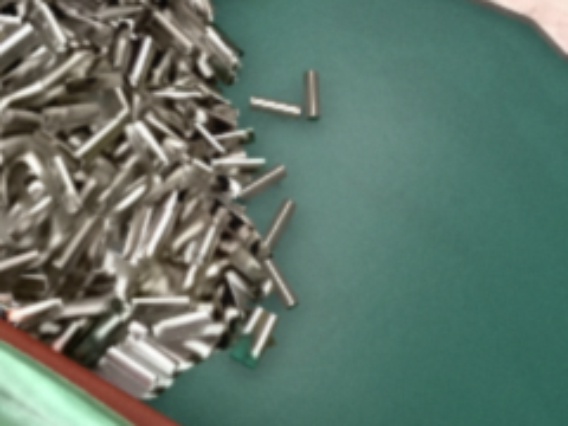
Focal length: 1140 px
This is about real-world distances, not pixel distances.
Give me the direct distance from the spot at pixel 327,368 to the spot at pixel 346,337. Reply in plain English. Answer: Just about 0.4in.
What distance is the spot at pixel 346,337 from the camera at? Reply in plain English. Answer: Around 13.6in.
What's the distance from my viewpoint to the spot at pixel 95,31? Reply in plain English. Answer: Maybe 14.1in.
